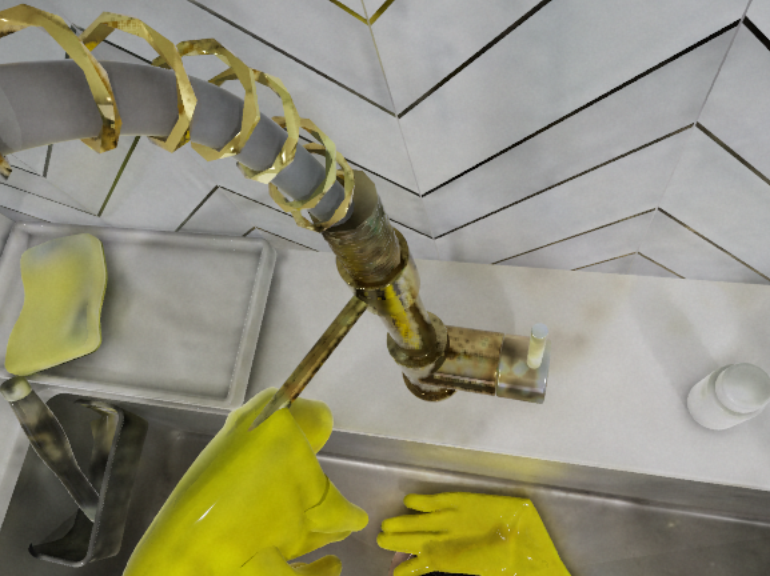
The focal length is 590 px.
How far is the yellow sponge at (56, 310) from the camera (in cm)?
53.1
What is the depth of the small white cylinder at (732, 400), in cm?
35.6
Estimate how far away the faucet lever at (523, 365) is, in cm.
38.7
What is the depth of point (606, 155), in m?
0.32
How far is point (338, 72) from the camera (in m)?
0.29
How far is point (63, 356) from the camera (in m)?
0.48
